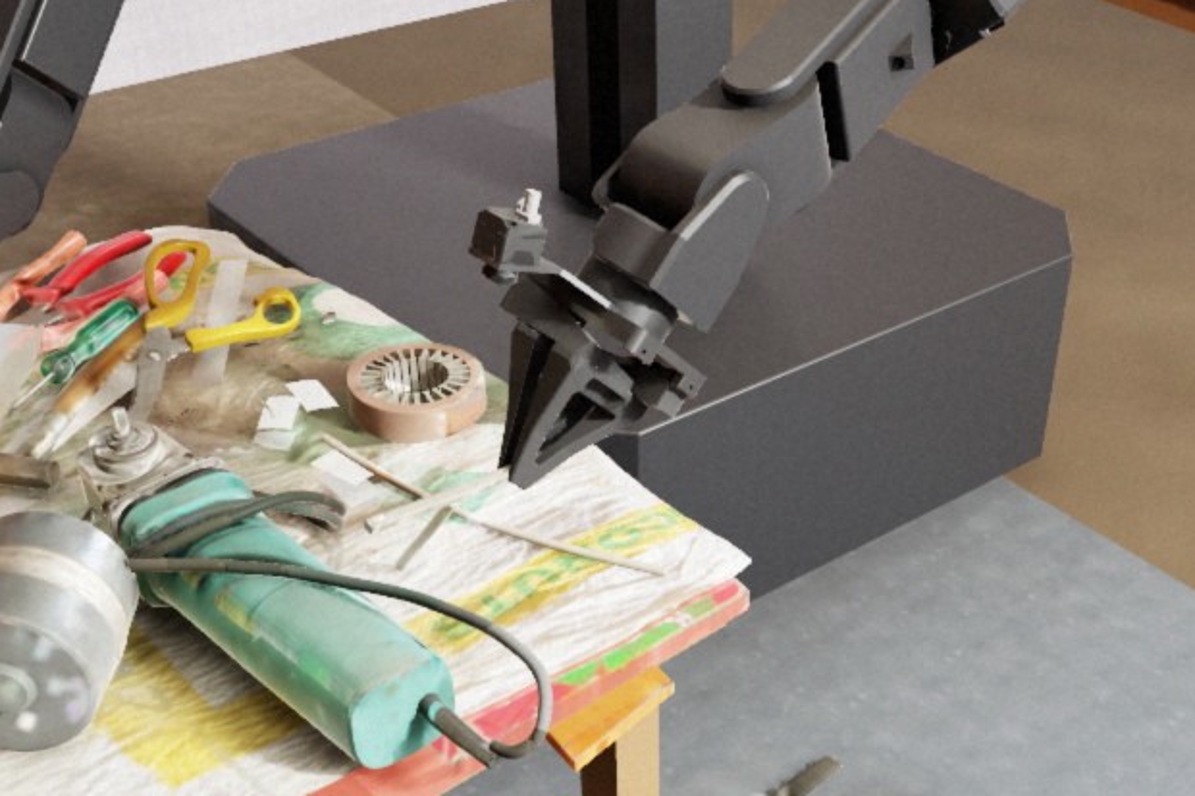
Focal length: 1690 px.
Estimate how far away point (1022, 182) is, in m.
2.202
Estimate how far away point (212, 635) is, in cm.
89.2
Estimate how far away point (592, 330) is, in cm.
133.9
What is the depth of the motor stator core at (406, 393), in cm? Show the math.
Physical span ~ 8.9 cm
Edge pixels: (347, 393), (485, 393)
Apparent span = 485 - 347 = 138 px
Depth = focal length * physical span / apparent span = 1690 * 8.9 / 138 = 109.0 cm
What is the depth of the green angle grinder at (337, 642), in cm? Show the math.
Physical span ~ 6.7 cm
Edge pixels: (290, 705), (369, 600)
Apparent span = sqrt((369 - 290)**2 + (705 - 600)**2) = 131 px
Depth = focal length * physical span / apparent span = 1690 * 6.7 / 131 = 86.4 cm
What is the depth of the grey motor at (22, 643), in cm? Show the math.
Physical span ~ 12.3 cm
Edge pixels: (11, 512), (31, 751)
Apparent span = sqrt((31 - 11)**2 + (751 - 512)**2) = 240 px
Depth = focal length * physical span / apparent span = 1690 * 12.3 / 240 = 86.6 cm
